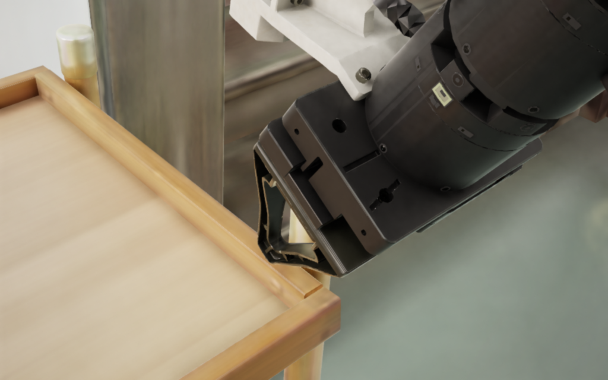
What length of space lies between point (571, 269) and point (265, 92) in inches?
25.76

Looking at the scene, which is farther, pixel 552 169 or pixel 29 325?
pixel 552 169

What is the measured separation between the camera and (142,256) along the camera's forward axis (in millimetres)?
423

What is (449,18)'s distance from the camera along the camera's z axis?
259mm

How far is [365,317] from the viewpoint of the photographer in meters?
1.352

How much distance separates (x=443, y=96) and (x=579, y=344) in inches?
46.15

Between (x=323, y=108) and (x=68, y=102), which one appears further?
(x=68, y=102)

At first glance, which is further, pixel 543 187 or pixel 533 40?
pixel 543 187

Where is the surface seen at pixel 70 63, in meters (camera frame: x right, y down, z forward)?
(-0.153, -0.082, 0.523)

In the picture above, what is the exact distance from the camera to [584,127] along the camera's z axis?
1.905m

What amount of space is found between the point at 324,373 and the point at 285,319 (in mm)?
905

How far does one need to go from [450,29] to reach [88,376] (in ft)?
0.728

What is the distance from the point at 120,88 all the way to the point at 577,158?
1.311 m

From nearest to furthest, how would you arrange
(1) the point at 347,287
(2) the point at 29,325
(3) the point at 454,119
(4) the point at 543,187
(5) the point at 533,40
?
(5) the point at 533,40 < (3) the point at 454,119 < (2) the point at 29,325 < (1) the point at 347,287 < (4) the point at 543,187

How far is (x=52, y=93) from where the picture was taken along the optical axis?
524 millimetres

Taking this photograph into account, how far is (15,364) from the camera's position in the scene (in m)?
0.363

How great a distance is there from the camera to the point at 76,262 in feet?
1.367

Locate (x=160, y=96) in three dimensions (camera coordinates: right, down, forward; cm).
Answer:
(-14.0, -9.1, 77.7)

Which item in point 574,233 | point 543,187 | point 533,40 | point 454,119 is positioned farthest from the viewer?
point 543,187

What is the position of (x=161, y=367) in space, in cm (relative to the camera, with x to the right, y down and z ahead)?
(-6.5, 8.1, 36.6)

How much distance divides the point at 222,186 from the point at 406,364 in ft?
1.735

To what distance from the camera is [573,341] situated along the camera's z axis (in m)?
1.331

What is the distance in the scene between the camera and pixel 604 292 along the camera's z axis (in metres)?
1.432
